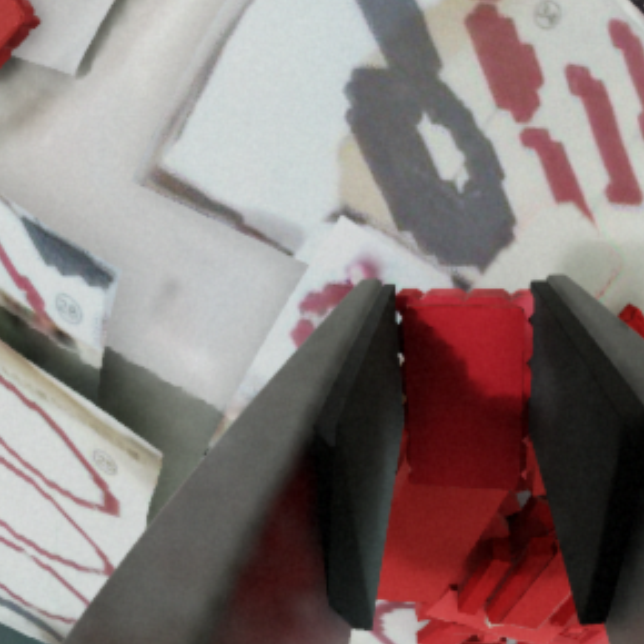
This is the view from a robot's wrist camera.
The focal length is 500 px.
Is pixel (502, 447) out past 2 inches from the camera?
Yes

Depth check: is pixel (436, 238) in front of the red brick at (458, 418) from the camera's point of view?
No

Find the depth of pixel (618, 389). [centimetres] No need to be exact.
4 centimetres

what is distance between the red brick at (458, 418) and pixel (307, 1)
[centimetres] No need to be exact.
11 centimetres

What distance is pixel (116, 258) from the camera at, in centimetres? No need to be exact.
14 centimetres

